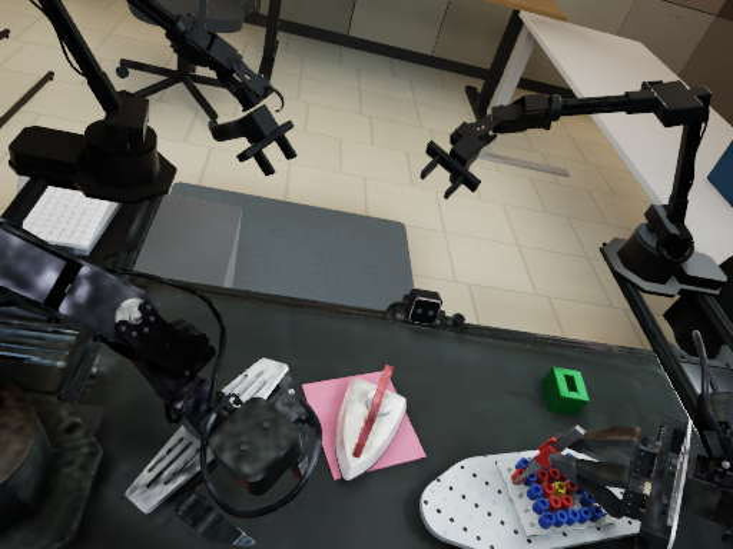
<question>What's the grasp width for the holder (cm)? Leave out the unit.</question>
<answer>5.7</answer>
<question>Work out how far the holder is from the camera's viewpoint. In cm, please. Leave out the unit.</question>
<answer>75.9</answer>
